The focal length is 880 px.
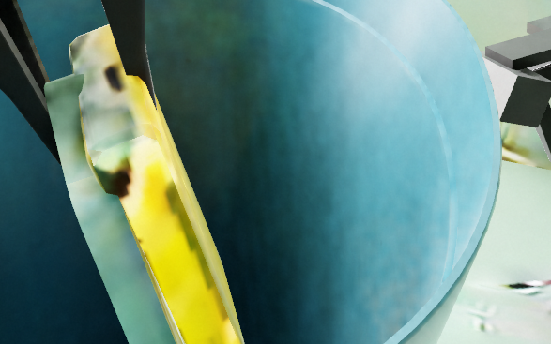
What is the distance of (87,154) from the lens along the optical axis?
24.3cm

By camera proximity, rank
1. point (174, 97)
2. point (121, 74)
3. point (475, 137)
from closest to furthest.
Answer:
point (475, 137)
point (121, 74)
point (174, 97)

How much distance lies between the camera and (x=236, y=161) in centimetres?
40.0

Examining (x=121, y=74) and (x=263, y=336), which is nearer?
(x=121, y=74)

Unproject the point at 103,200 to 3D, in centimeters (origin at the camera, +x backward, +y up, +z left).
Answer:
(-24.8, -0.8, 4.9)

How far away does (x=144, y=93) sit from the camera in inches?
10.20

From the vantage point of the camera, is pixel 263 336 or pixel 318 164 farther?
pixel 263 336

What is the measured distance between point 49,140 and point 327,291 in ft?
0.477

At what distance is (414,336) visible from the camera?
153 millimetres

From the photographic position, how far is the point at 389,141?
12.42 inches

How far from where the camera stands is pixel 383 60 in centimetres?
32.2

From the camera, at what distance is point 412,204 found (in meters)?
0.284

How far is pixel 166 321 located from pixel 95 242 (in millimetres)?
33

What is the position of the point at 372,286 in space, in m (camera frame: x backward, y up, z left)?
(-0.315, -0.041, -0.034)

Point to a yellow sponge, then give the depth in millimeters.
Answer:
(161, 204), 256 millimeters

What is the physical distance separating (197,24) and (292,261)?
0.112 meters

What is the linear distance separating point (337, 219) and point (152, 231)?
0.114 meters

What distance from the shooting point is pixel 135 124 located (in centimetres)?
24.4
